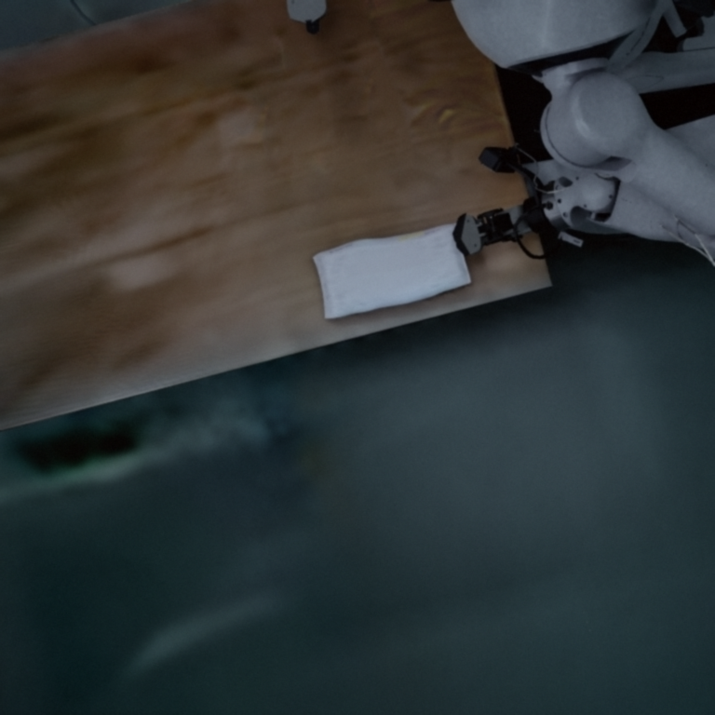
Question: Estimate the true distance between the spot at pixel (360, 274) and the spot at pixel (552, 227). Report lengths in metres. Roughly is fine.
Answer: 0.3 metres

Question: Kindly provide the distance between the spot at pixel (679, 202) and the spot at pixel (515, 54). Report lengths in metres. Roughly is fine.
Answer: 0.3 metres

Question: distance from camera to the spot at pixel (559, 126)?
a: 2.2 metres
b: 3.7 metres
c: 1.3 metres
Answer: b: 3.7 metres

